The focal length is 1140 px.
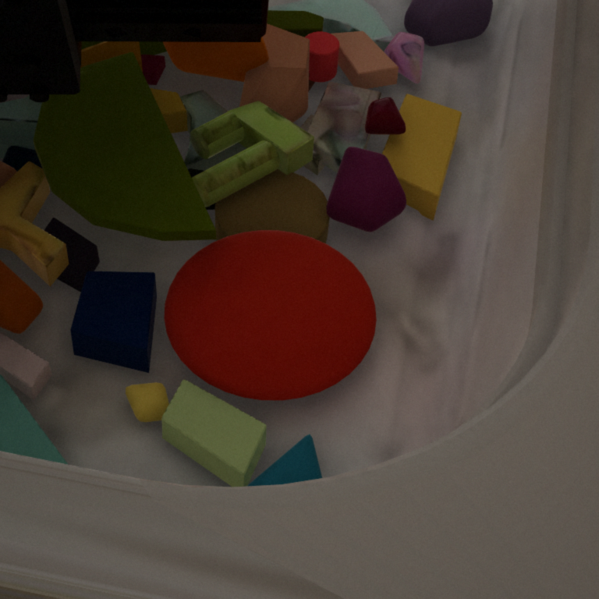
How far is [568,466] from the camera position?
5.72 inches

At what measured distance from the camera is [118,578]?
13.3cm

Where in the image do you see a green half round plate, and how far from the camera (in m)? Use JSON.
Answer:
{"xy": [156, 197], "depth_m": 0.260}

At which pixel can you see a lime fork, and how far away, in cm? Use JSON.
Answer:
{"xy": [255, 127], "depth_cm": 28.4}

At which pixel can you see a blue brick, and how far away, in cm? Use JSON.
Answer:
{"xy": [105, 312], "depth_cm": 25.2}

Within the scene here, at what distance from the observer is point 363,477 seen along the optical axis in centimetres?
14.3

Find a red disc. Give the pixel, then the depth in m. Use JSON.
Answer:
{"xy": [247, 327], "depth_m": 0.244}

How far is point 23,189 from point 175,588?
0.518 ft

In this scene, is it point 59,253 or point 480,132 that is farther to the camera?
point 480,132

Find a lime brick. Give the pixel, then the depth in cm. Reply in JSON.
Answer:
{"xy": [210, 438], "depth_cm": 23.4}

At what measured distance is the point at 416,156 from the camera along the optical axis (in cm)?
29.2

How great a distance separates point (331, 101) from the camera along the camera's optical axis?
0.30m

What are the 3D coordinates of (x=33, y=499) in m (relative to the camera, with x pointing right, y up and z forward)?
(-0.032, -0.024, 0.138)

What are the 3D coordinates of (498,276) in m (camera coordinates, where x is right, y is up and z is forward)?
(0.042, 0.005, 0.240)

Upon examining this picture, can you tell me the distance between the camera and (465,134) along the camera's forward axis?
12.33 inches

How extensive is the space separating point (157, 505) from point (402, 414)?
12.3 cm

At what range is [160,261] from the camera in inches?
10.87

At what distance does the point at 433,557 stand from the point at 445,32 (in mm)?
221

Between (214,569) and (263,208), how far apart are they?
0.502 ft

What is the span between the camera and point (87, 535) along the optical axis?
0.14m

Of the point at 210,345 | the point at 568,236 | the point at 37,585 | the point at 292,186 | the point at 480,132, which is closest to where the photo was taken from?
the point at 37,585

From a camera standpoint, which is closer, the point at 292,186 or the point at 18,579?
the point at 18,579
